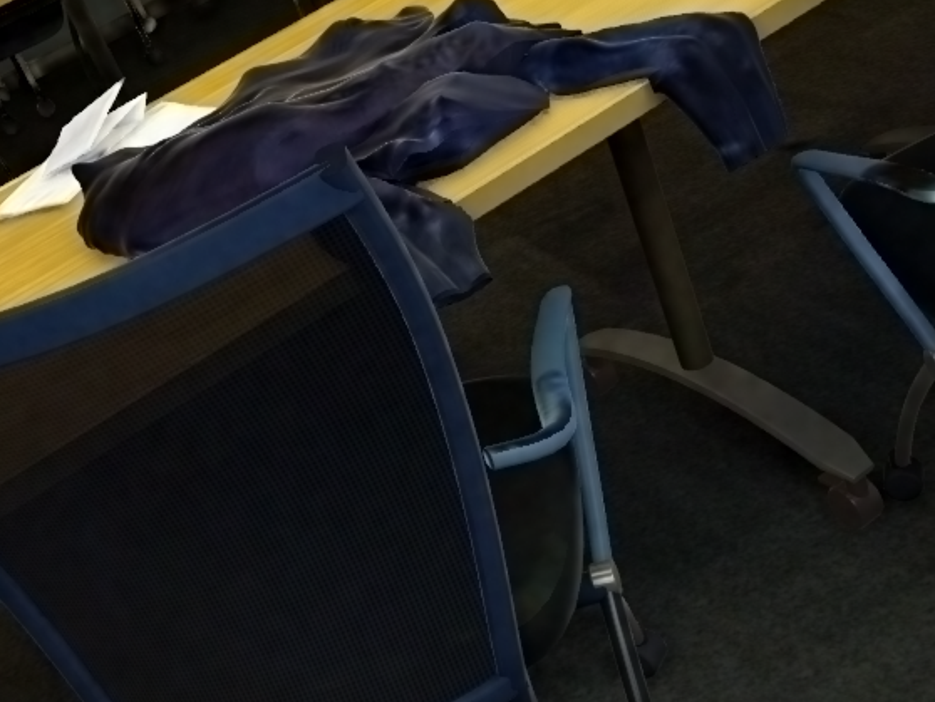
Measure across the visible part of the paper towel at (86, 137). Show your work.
Real span ≈ 14.5 cm
Edge pixels: (42, 176), (127, 102)
Span in pixels = √((127 - 42)² + (176 - 102)²) = 113 px
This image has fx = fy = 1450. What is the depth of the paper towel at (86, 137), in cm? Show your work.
Distance from the camera = focal length × real span / span in pixels = 1450 × 14.5 / 113 = 186.1 cm
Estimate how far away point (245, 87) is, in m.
1.626
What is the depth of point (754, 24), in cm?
141.6
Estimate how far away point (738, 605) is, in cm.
184.7
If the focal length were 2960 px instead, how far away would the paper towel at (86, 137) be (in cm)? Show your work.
Distance from the camera = focal length × real span / span in pixels = 2960 × 14.5 / 113 = 379.8 cm
